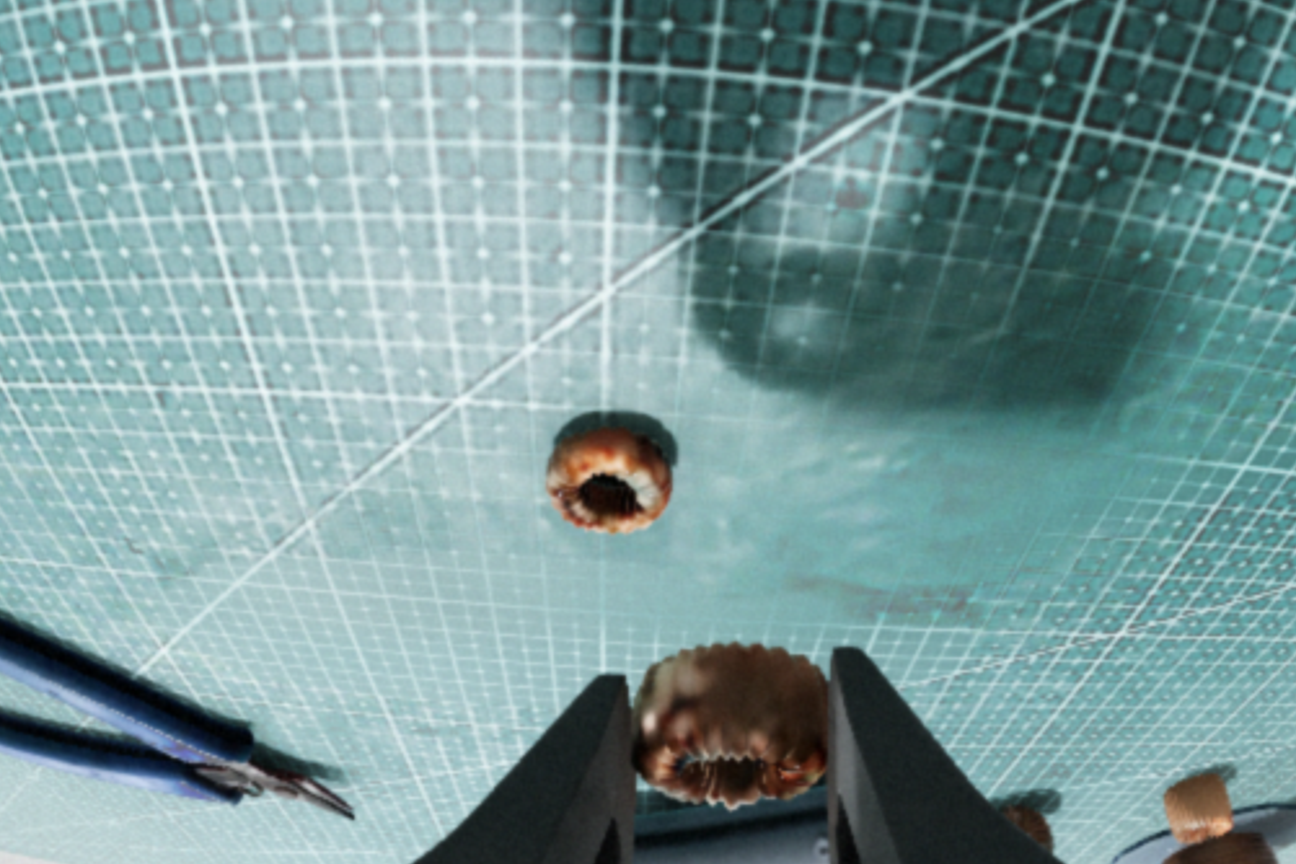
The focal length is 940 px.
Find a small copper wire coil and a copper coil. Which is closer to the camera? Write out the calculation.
Small copper wire coil: pixel (619, 513), depth ≈ 13.2 cm
Copper coil: pixel (707, 712), depth ≈ 9.1 cm
Compare the depths: 9.1 < 13.2
Answer: copper coil
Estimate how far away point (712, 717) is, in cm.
9.0
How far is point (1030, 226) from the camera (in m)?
0.103
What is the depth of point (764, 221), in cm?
10.3
